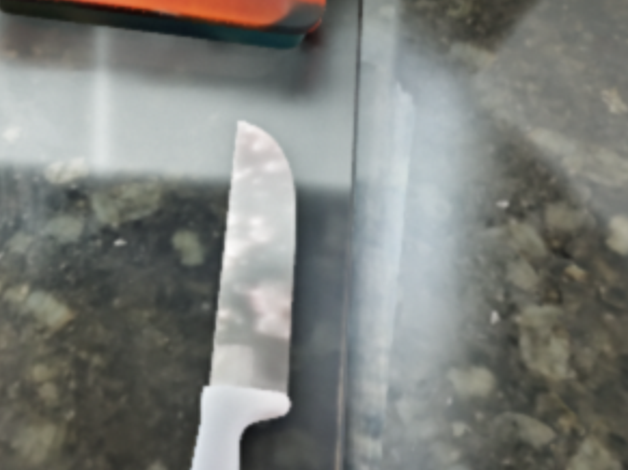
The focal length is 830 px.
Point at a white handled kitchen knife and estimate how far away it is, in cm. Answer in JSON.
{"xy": [251, 328], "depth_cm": 52.1}
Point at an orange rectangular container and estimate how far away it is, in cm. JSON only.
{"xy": [275, 42], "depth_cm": 61.8}
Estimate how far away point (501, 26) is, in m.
0.62
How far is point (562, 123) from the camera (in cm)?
57.6
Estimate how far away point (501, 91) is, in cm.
58.9
